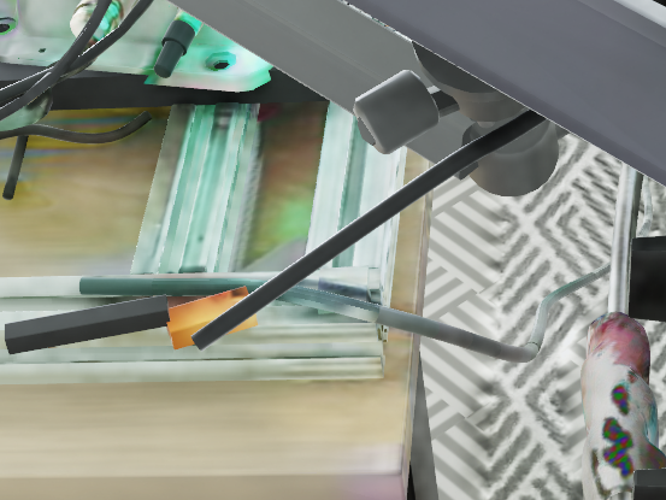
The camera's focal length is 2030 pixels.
Prompt: Seen from the camera, which is farther off, the spot at pixel (134, 69) or the spot at pixel (570, 357)?
Response: the spot at pixel (570, 357)

Prompt: Report the depth value at the spot at pixel (367, 468). Measure in centimetres.
Response: about 91.9 cm

Prompt: Tell me how far it is between the spot at pixel (534, 483) and the spot at pixel (640, 57). Measure in centimetres.
Response: about 163.5 cm

Prompt: Is the spot at pixel (47, 68) set back farther from the camera than the spot at pixel (534, 483)? (yes/no)
Response: no

Prompt: Where along the depth axis is the spot at pixel (479, 439), counting from the camera? Measure in centimetres.
Response: about 207.4 cm

Prompt: Where along the depth axis is the spot at pixel (640, 57), counting from the camera? Measure in centimetres.
Response: about 41.3 cm

Prompt: how far apart the spot at pixel (479, 439) and the spot at pixel (134, 69)
Measure in centimetres.
Response: about 107.9 cm

Prompt: How far does the spot at pixel (47, 68) sit from the spot at pixel (367, 468)? Measure in centimetres.
Response: about 24.9 cm

